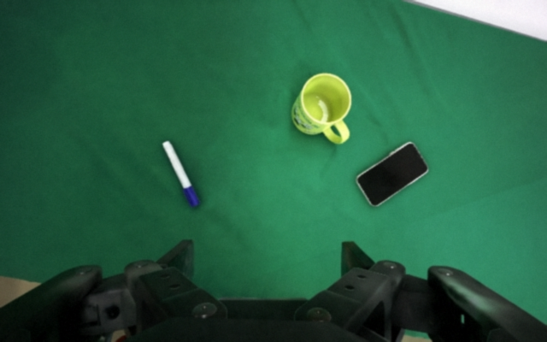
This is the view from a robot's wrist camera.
Straight-line distance, point (400,96) to the black smartphone at (410,169): sixteen centimetres.
The estimated distance from the yellow green mug at (330,103) to the white marker at (168,152) is thirty-three centimetres.
A straight line from point (520,90) to point (476,68) would be twelve centimetres long.
